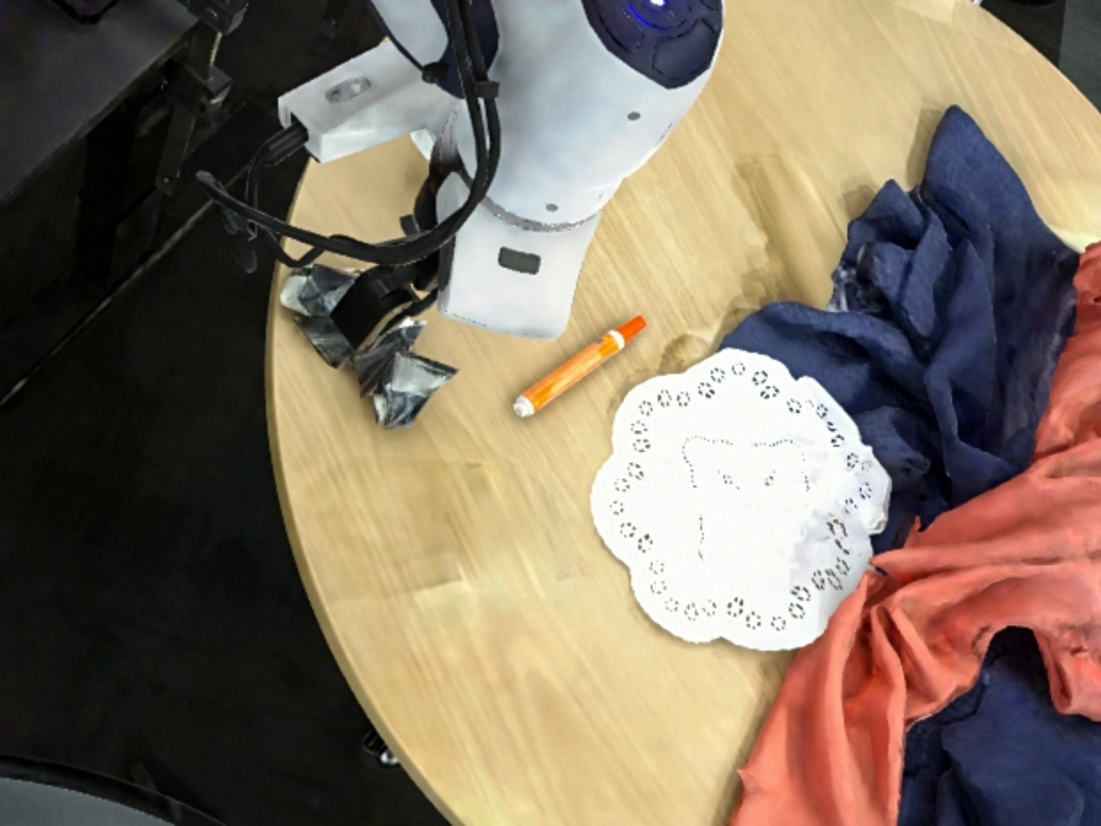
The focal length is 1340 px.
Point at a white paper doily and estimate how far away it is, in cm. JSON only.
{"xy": [752, 539], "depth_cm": 99.8}
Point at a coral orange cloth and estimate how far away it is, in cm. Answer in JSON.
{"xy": [926, 619], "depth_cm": 101.4}
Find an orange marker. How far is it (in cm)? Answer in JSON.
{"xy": [607, 341], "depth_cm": 100.8}
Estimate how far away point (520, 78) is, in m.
0.57
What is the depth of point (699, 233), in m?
1.09
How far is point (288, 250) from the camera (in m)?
0.96
